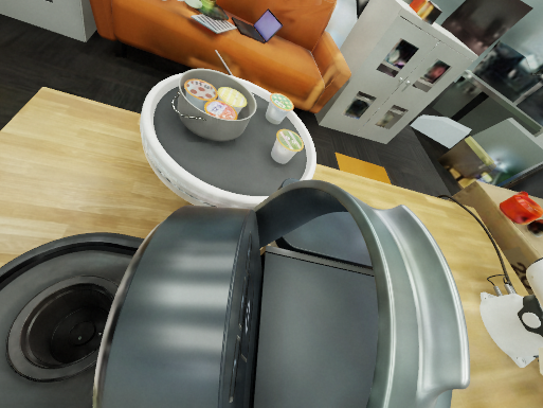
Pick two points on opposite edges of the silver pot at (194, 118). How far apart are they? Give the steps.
Physical size ≈ 12.2 cm
Edge pixels: (179, 88), (248, 122)
Size in the image = √((248 − 179)² + (122 − 88)²) = 77 px
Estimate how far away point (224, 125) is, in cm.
36.7
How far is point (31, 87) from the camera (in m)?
1.33
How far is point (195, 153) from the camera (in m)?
0.37
